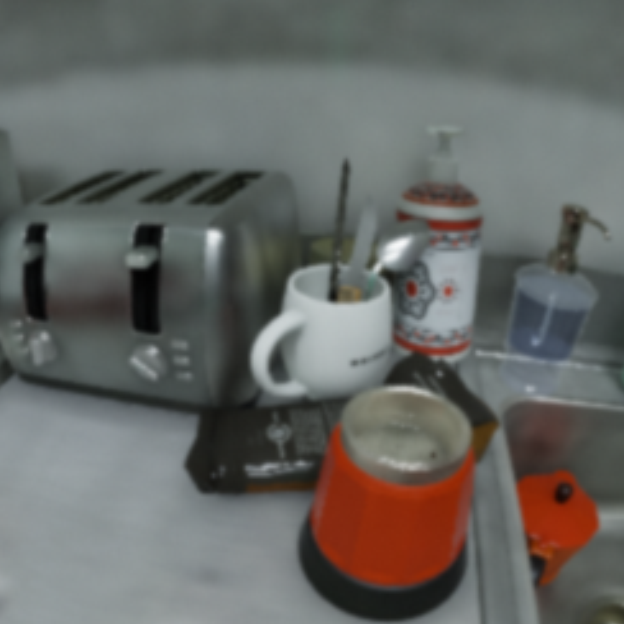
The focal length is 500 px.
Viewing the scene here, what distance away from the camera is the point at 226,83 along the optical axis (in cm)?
53.2

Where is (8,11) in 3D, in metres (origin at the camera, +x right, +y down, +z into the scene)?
(-0.421, -0.425, 0.514)

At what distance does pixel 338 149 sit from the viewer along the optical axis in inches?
21.54

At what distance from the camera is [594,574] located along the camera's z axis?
17.53 inches

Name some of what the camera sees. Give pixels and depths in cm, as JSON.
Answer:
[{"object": "red container", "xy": [405, 517], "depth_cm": 22.9}, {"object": "steel toaster", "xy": [72, 277], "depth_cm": 38.3}]

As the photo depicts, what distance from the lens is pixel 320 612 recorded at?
260mm

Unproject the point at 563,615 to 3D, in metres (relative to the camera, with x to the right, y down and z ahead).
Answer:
(0.265, 0.316, 0.404)

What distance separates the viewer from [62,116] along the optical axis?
1.890ft

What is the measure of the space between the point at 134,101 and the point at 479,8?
1.354ft

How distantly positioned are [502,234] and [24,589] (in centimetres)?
58.4

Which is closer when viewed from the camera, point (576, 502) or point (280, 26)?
point (576, 502)

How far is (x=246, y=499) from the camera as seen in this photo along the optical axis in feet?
1.122

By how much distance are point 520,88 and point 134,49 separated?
45.0 centimetres

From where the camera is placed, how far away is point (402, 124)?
521 mm

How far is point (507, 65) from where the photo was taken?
46.8 centimetres

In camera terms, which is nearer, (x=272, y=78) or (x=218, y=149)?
(x=272, y=78)

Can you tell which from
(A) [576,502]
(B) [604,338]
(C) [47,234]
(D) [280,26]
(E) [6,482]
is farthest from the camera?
(B) [604,338]

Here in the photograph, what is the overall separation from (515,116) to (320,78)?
0.716ft
